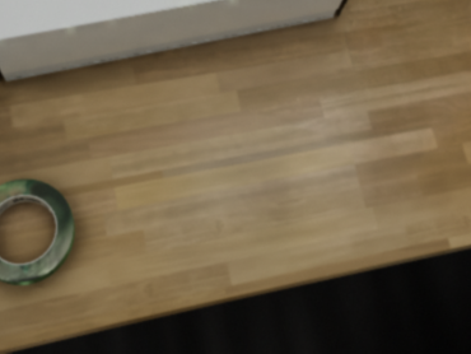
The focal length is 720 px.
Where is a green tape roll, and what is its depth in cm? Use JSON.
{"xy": [28, 276], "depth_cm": 75.0}
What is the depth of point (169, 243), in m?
0.803
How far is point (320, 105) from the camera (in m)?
0.879
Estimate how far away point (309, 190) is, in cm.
84.4
